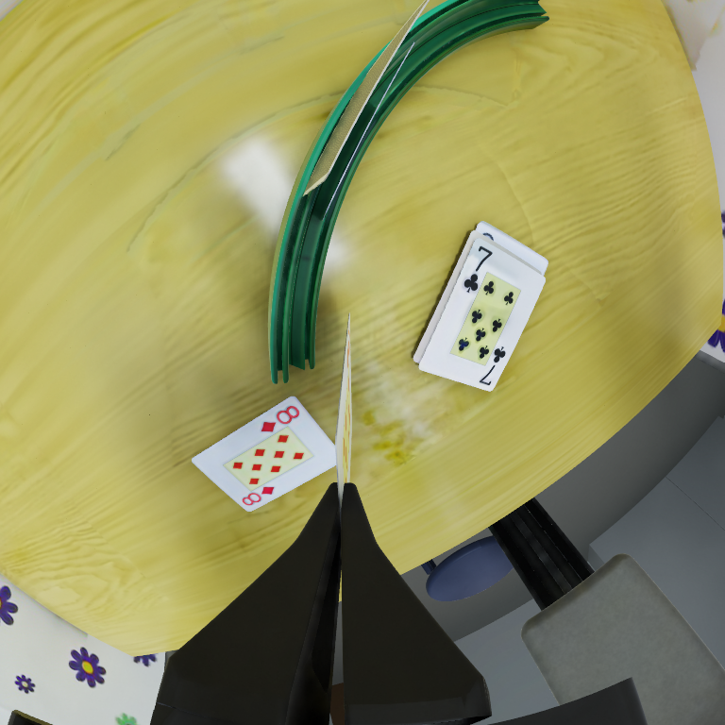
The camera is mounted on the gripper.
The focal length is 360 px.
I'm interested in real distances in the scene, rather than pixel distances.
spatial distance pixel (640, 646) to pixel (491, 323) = 38.8 cm.
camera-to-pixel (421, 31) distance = 10.8 cm.
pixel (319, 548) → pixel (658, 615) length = 43.0 cm.
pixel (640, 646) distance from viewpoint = 20.5 cm.
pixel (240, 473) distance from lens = 22.5 cm.
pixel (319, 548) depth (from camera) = 6.8 cm.
